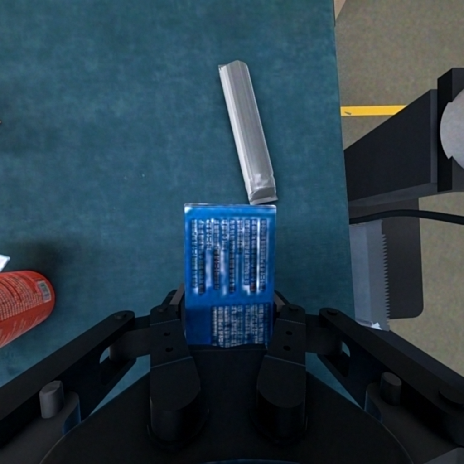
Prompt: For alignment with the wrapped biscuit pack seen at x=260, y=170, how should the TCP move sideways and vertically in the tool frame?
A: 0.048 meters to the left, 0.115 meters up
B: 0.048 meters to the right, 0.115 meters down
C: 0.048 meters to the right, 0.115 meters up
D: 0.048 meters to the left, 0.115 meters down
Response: C: 0.048 meters to the right, 0.115 meters up

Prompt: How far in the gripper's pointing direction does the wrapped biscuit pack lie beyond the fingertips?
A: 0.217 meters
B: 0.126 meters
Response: B: 0.126 meters

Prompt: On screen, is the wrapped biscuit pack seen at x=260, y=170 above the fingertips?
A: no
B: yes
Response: B: yes

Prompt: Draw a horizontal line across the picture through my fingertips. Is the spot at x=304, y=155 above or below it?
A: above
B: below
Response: A: above

